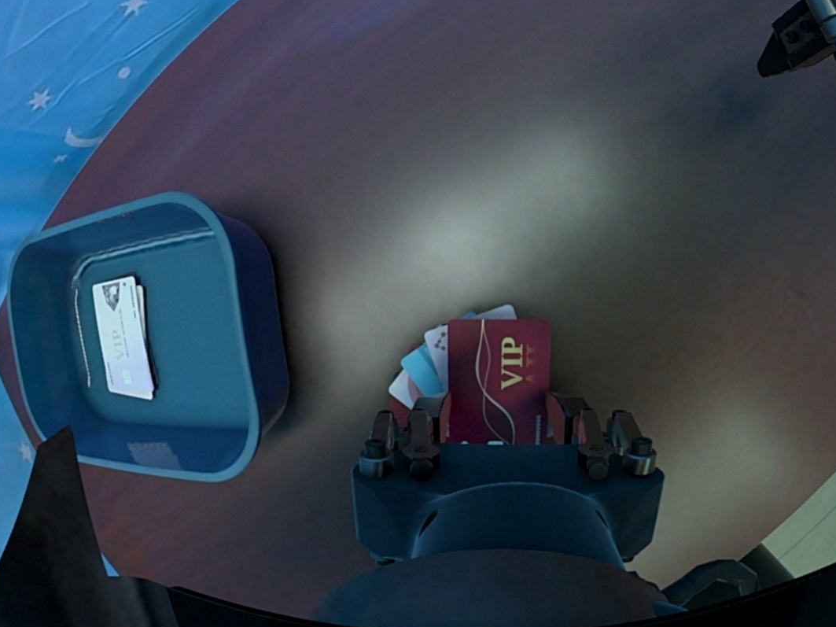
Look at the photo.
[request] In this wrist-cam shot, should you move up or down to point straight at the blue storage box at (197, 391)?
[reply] Needs to go down.
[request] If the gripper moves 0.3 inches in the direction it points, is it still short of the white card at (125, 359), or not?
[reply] yes
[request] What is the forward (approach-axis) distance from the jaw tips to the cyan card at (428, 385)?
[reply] Close to 1.0 inches.
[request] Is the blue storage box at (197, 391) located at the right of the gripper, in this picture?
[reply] no
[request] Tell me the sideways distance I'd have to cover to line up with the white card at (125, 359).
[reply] It comes to 11.0 inches left.
